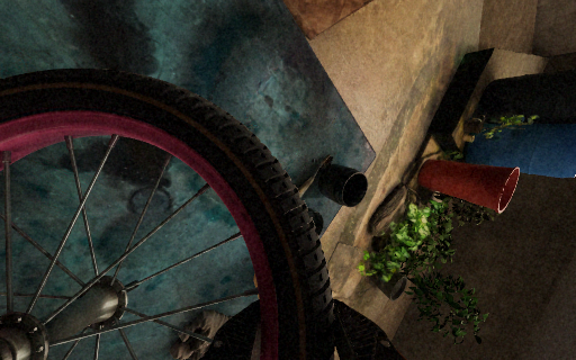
I'd like to know the distance between point 187,153 and the beige toothbrush seen at 303,189.
[1] 301 millimeters
[2] 507 millimeters
1
From where this photo was taken, how far away is point 134,219?
[1] 283 millimeters
[2] 541 millimeters
1
The pink rimmed bicycle wheel seen at 285,239 and the dark green jar seen at 350,180: which of them is farther from the lens?
[1] the dark green jar
[2] the pink rimmed bicycle wheel
1
Please tell me the depth of the beige toothbrush seen at 303,189 as seen from the camera.
[1] 417 millimeters
[2] 733 millimeters
[3] 1286 millimeters
1
Which is closer to where the photo was taken from, point 32,23 or point 187,153?
[1] point 32,23
[2] point 187,153
2
